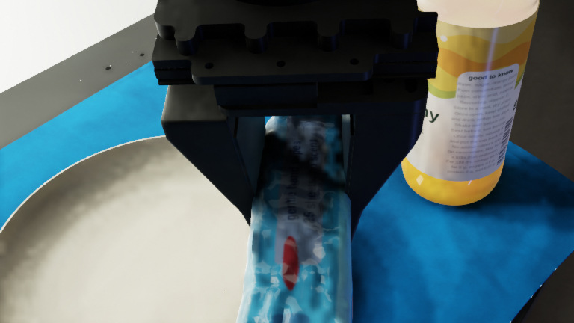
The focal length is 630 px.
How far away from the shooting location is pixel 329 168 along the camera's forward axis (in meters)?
0.222

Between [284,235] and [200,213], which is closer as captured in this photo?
[284,235]

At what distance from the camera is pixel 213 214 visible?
41.2 cm

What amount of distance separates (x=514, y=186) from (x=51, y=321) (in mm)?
299

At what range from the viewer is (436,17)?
0.564 ft

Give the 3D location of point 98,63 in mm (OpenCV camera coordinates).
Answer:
(-172, -90, 575)

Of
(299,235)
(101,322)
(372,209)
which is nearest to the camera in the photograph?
(299,235)

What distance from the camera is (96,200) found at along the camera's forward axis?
1.386 ft

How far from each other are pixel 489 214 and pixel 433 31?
0.819 feet

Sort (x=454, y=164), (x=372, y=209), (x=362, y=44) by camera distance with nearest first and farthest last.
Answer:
(x=362, y=44), (x=454, y=164), (x=372, y=209)

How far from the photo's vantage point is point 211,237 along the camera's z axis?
0.396 metres

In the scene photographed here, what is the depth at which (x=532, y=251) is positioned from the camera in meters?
0.374

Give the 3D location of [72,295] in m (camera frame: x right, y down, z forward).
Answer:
(-0.125, 0.078, 0.368)

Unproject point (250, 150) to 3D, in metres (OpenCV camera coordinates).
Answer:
(-0.012, -0.004, 0.214)

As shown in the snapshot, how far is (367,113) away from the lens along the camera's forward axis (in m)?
0.181

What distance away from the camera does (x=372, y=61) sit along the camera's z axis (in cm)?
17.1

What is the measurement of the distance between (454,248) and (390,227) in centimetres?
4.1

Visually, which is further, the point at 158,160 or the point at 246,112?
the point at 158,160

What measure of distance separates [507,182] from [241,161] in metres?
0.272

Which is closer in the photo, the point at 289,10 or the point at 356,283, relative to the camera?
the point at 289,10

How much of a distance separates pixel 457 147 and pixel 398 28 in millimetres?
214

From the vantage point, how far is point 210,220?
0.408m

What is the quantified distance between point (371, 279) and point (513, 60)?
145 mm
